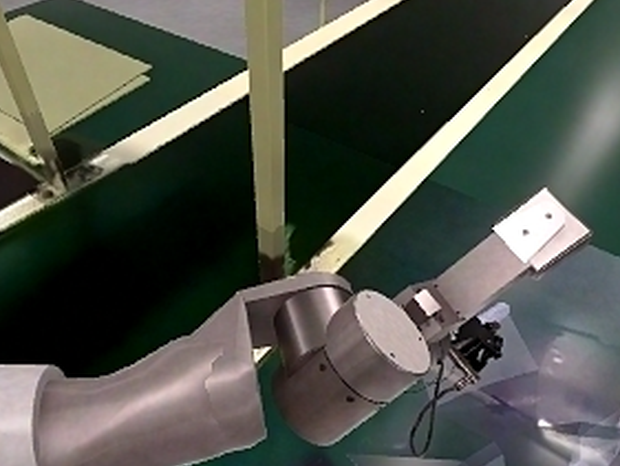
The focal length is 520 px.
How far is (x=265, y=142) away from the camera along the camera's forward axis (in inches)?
21.36

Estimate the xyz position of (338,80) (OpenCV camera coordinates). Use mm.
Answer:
(67, -364, 1258)

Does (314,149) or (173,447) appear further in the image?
(314,149)

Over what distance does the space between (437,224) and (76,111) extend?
794mm

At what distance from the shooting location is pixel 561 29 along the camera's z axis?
4.891 ft

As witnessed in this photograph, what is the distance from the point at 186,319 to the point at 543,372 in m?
0.488

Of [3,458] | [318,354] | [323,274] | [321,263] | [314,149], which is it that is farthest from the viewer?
[314,149]

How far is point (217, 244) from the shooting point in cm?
84.1

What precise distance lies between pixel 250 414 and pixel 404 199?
27.87 inches

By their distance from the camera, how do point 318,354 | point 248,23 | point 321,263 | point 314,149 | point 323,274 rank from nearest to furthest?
1. point 318,354
2. point 323,274
3. point 248,23
4. point 321,263
5. point 314,149

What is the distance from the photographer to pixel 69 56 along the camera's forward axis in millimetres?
1295

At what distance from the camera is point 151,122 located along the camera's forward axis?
3.611 ft

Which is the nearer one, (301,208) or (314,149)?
(301,208)

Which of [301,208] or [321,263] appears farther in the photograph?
[301,208]

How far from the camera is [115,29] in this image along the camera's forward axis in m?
1.440

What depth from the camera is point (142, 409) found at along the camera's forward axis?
0.260 m

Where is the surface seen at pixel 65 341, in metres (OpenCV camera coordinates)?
(-0.338, 0.150, 0.694)

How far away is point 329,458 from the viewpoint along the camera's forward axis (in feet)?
1.932

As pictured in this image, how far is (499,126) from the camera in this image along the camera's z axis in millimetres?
1117

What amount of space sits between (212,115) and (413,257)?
0.564 meters

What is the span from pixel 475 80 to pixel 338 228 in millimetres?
637

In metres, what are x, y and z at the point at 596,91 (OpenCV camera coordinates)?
(0.664, -0.325, 1.239)

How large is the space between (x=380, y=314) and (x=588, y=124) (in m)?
1.033
